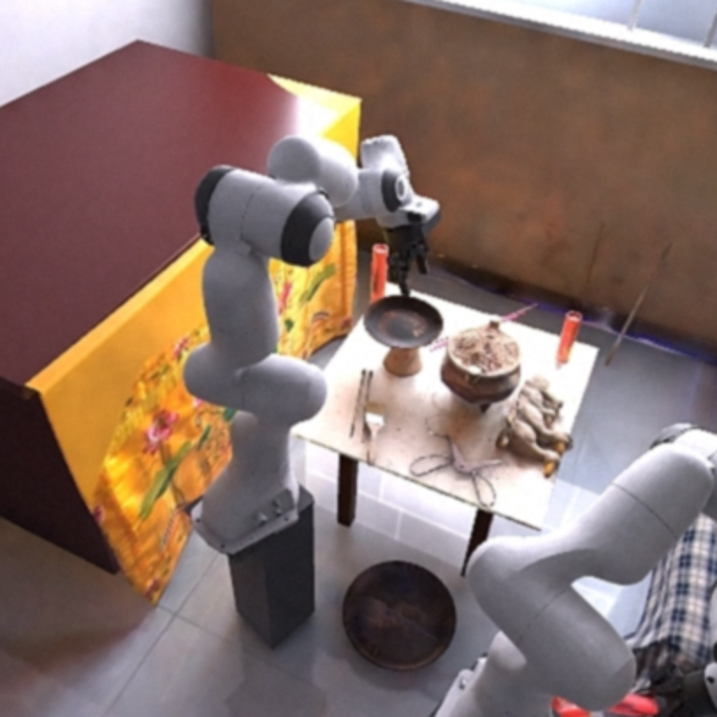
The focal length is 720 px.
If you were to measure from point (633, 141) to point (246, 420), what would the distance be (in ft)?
5.237

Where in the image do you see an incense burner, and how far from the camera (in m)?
(489, 368), 1.561 m

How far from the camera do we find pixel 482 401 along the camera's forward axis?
5.276 feet

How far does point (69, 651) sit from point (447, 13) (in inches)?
81.81

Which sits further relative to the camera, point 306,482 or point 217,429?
point 306,482

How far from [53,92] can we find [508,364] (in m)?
1.447

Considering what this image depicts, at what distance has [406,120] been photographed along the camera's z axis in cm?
250.9

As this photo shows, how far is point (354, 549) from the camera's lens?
198.0 cm

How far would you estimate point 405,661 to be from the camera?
1.759m

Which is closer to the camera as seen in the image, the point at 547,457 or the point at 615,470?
the point at 547,457

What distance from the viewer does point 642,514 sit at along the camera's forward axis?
0.925 meters

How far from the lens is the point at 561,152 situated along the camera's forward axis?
2.332 m

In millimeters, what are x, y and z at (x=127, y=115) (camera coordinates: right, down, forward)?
(-614, -649, 1911)

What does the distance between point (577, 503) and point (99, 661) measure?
1.352 meters

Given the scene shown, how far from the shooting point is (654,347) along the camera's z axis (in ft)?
8.635

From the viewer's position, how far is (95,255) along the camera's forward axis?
1.472 metres

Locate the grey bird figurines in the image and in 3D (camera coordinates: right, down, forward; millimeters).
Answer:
(542,431), at (413, 163, 1605)

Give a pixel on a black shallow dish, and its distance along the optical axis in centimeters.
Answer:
(387, 320), 171.8 centimeters

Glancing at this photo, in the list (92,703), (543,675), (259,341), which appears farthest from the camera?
(92,703)

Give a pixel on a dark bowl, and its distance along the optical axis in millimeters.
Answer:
(422,610), 1859 millimeters

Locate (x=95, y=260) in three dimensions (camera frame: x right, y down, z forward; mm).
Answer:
(-530, -198, 1460)
